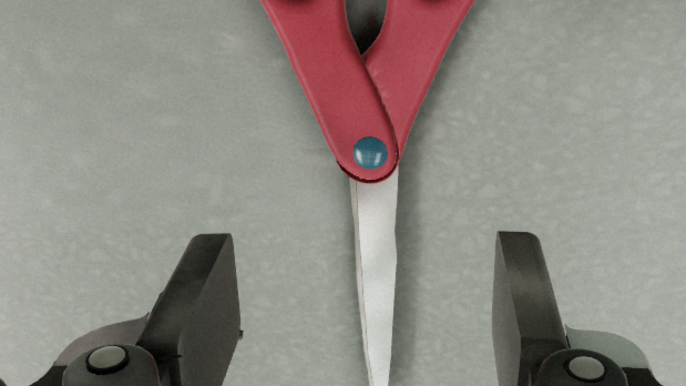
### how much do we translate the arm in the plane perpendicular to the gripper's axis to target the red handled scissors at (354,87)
0.006 metres left / 0.015 metres up

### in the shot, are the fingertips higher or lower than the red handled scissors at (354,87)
Lower

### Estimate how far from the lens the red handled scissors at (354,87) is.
Around 0.219 metres

